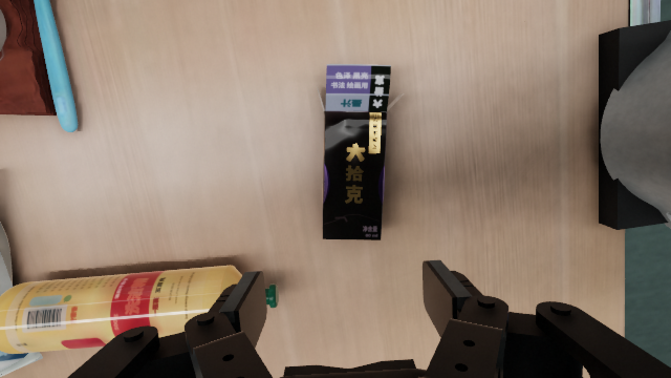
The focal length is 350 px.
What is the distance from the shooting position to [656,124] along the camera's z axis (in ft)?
0.841

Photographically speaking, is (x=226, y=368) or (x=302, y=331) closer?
(x=226, y=368)

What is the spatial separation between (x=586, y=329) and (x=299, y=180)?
0.834 ft

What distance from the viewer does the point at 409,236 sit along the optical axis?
1.086 ft

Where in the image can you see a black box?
(347, 169)

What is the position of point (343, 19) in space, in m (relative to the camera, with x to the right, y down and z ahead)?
(0.007, -0.143, 0.293)

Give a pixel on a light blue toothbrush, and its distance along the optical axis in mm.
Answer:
(64, 95), 292 mm

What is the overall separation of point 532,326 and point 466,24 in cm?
27.1

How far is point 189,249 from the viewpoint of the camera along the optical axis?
1.083 ft

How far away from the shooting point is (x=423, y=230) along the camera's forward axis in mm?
330

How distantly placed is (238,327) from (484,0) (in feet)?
1.027

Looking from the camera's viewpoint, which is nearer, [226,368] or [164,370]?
[226,368]

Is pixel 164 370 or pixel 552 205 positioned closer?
pixel 164 370

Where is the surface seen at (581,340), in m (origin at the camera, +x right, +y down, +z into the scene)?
(0.059, 0.036, 0.084)

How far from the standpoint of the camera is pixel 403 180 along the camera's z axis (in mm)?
320

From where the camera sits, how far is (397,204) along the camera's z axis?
0.325 metres

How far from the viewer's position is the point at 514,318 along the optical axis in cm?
10.4

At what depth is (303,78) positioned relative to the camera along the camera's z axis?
30.1 centimetres

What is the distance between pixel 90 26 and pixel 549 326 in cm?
37.1
